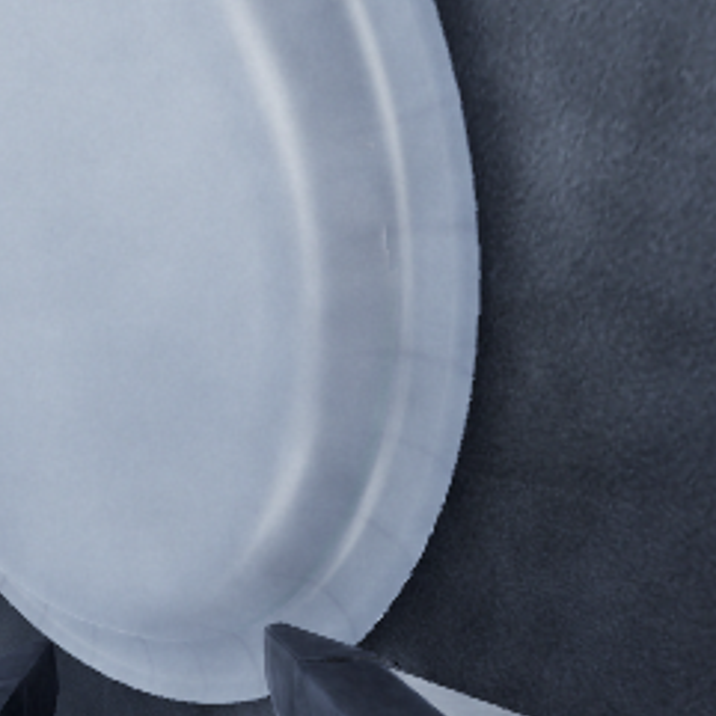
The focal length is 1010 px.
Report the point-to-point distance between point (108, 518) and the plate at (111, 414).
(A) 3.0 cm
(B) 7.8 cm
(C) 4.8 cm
A
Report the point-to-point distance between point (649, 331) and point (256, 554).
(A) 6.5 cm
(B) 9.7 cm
B
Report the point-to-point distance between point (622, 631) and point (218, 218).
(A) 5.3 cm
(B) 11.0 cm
B
